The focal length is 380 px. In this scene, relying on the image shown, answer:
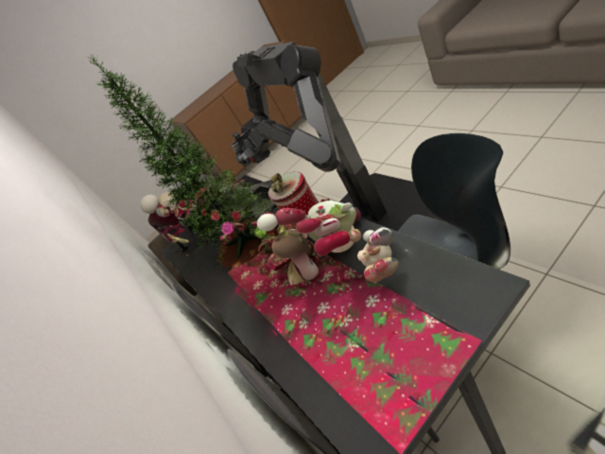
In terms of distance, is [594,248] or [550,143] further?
[550,143]

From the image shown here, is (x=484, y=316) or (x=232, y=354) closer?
(x=484, y=316)

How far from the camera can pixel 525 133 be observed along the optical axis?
7.923 ft

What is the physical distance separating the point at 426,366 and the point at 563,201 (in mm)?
1535

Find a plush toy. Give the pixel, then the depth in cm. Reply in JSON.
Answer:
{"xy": [306, 268], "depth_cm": 128.0}

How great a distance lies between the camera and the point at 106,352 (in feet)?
1.580

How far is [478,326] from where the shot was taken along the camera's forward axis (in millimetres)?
932

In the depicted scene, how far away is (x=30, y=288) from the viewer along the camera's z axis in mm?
456

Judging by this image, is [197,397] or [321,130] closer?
[197,397]

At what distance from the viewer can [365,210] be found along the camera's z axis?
2.170 m

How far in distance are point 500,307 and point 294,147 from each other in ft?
2.713

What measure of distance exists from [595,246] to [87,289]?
2.005 metres

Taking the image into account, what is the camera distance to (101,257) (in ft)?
3.274

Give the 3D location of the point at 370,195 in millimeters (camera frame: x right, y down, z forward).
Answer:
(362, -170, 2021)

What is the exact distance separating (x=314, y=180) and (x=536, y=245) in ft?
5.859

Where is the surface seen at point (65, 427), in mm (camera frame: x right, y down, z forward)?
(-182, 154, 290)

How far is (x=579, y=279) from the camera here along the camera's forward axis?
5.399 ft

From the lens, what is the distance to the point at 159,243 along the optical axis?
252.8cm
